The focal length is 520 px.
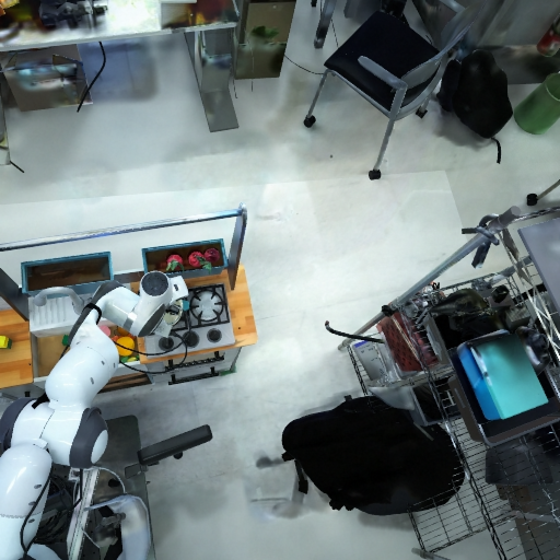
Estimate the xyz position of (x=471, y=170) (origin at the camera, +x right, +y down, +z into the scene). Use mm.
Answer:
(1059, -606, 2858)

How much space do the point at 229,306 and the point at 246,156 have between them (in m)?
1.139

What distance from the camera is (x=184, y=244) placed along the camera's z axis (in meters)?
1.655

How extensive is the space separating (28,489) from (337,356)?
5.257ft

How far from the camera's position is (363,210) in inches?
104.75

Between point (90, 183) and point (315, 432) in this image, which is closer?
point (315, 432)

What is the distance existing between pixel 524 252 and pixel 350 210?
3.131ft

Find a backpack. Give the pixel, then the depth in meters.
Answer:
[385,471], 2.098 meters

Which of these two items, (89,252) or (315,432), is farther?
(89,252)

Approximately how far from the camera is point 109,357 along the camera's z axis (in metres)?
1.152

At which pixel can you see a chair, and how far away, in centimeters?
(375, 60), 239.1 centimeters

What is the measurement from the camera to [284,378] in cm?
230.3

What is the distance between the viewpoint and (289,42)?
2.959 meters

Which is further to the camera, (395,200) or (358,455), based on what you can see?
(395,200)

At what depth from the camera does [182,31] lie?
7.057ft

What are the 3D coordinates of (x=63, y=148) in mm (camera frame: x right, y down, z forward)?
(-1047, -639, 2512)

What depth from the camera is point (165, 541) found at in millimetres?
2015

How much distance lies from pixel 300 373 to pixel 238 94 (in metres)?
1.519

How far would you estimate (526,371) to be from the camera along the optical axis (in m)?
1.449
